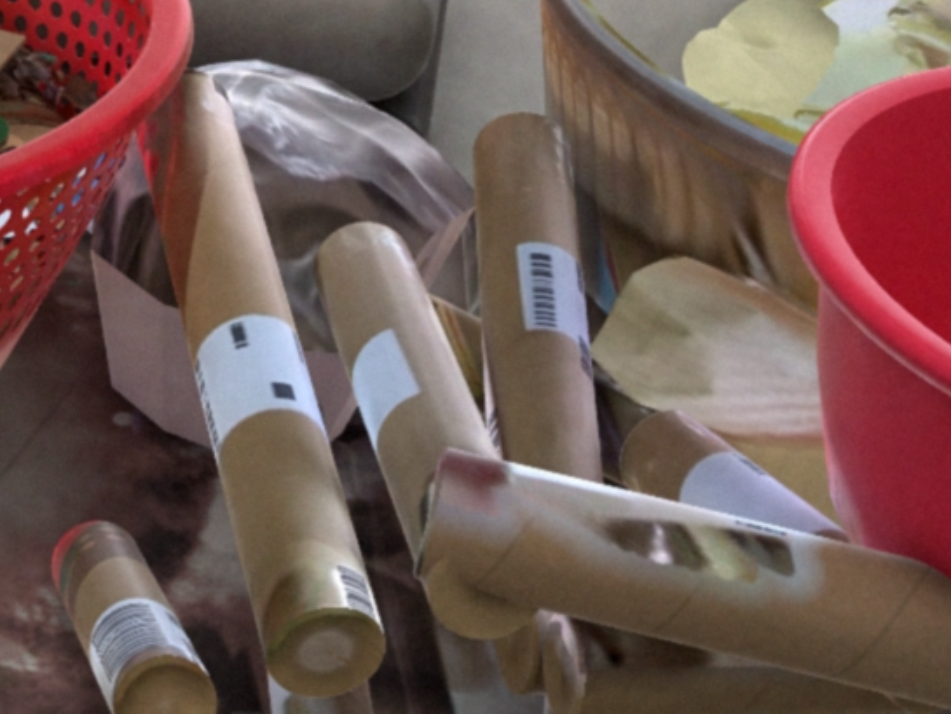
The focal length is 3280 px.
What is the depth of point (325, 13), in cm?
192.5
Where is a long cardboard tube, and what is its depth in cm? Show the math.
Location: (517, 332)
Endpoints: (480, 305), (584, 294)
Size in pixels = √((584 - 480)² + (305 - 294)²) = 105 px
Real size ≈ 5.4 cm
Depth = focal length × real size / size in pixels = 3280 × 5.4 / 105 = 168.7 cm
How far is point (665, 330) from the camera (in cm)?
169.3
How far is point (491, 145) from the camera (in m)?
1.803
